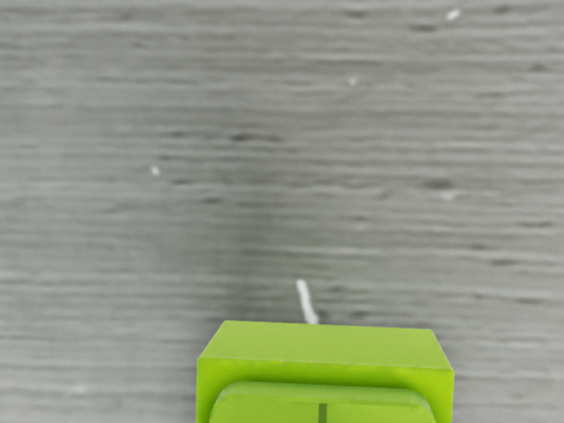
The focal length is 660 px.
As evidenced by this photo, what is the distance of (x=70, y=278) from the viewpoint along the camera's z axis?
13.5 centimetres

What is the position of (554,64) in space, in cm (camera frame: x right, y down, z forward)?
(5.2, -2.8, 12.5)

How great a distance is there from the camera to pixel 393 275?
0.430 ft

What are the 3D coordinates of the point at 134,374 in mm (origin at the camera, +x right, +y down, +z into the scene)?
(-30, 33, 137)

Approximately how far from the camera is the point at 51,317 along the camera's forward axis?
13.6 centimetres

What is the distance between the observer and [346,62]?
12.7 cm

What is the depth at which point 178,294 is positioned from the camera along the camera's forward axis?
0.440 ft

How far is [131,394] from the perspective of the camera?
5.40 inches

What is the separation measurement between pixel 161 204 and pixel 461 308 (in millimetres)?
64

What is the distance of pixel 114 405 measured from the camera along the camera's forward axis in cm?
13.8

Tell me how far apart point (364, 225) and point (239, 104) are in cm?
3.4

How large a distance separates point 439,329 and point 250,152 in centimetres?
5.2

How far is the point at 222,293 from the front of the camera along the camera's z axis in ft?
0.438

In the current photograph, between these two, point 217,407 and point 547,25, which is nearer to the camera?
point 217,407

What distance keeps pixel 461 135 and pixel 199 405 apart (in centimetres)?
7.5

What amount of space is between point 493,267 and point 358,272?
0.089 ft

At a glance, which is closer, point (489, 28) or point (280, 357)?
point (280, 357)

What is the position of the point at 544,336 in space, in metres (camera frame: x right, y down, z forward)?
(0.053, 0.025, 0.130)

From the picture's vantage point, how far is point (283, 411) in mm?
77

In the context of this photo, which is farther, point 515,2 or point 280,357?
point 515,2

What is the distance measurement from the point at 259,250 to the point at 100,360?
0.040 m
